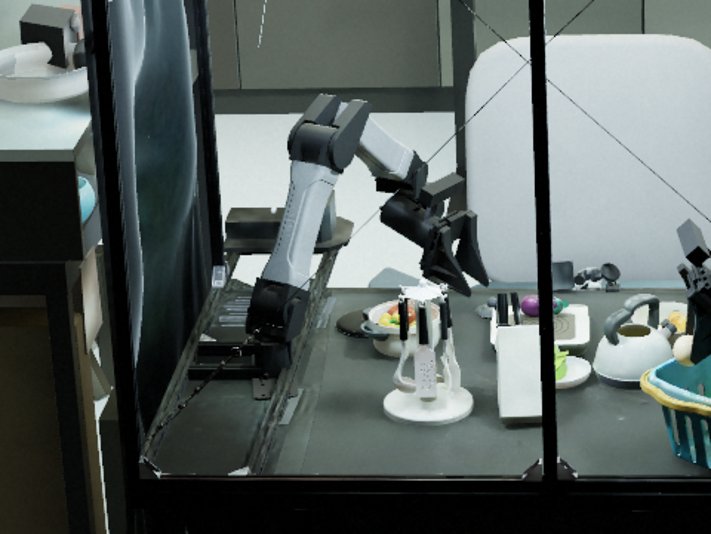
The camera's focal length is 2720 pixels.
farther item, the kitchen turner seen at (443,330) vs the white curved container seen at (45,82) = The white curved container
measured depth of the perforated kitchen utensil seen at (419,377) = 13.5 ft
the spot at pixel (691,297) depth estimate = 12.5 ft
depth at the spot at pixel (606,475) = 12.7 ft
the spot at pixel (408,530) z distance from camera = 13.0 ft
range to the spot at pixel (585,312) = 14.4 ft
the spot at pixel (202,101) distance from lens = 14.8 ft
